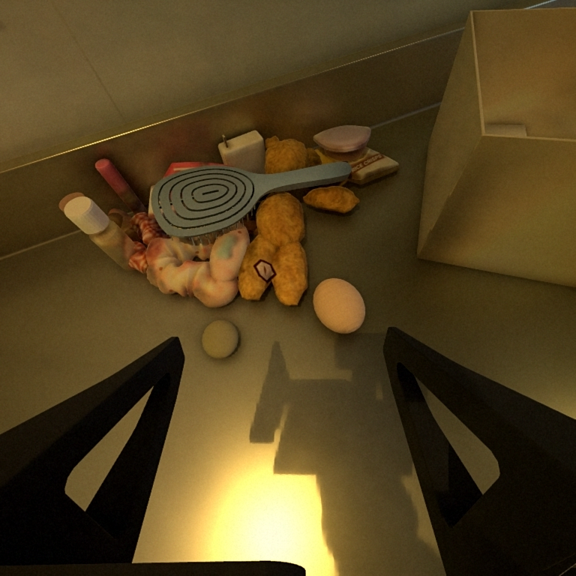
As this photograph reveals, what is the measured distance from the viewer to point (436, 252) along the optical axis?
0.285m

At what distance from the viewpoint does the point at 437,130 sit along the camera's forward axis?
0.334 m

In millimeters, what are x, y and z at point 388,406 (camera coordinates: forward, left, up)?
(232, -88, -104)

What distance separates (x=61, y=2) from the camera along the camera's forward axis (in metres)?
0.233

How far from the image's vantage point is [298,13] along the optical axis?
303 millimetres

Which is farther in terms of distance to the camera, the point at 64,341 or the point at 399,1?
the point at 399,1

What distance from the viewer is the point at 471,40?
248mm

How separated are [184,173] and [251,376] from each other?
233mm

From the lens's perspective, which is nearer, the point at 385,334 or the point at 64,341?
the point at 385,334

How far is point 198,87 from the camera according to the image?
320 mm

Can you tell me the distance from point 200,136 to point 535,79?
394mm

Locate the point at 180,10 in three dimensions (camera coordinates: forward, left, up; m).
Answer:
(0.265, 0.107, 0.276)

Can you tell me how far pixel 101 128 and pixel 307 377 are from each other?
1.208 feet

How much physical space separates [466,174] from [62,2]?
0.373 metres

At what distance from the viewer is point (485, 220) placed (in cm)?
23.3

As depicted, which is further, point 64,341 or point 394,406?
point 64,341

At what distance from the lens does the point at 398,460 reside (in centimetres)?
21.3
